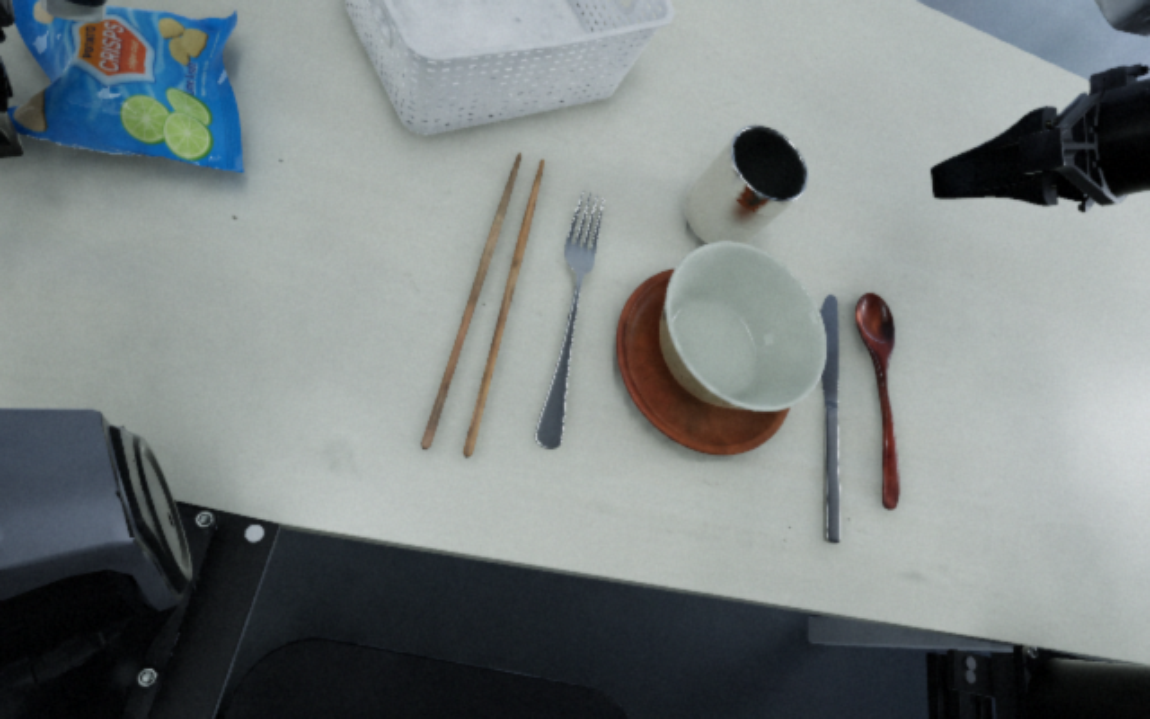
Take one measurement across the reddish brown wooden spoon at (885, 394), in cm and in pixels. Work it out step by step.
Real size ≈ 17.3 cm
Edges: (870, 293), (900, 492)
Apparent size = sqrt((900 - 870)^2 + (492 - 293)^2) = 201 px
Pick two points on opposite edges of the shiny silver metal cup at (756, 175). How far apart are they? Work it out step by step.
Real size ≈ 9.7 cm
Edges: (697, 235), (790, 142)
Apparent size = sqrt((790 - 697)^2 + (235 - 142)^2) = 132 px
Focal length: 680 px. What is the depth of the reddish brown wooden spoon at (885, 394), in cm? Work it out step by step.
Depth = focal length * real size / apparent size = 680 * 17.3 / 201 = 58.5 cm
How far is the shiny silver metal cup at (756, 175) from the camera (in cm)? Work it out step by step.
Depth = focal length * real size / apparent size = 680 * 9.7 / 132 = 50.0 cm
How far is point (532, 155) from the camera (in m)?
0.536
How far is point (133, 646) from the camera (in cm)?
27.9
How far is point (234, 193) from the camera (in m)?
0.444
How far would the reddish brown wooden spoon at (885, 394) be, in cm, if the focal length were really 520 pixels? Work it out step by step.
Depth = focal length * real size / apparent size = 520 * 17.3 / 201 = 44.8 cm
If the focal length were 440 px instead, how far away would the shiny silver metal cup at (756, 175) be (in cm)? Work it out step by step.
Depth = focal length * real size / apparent size = 440 * 9.7 / 132 = 32.3 cm
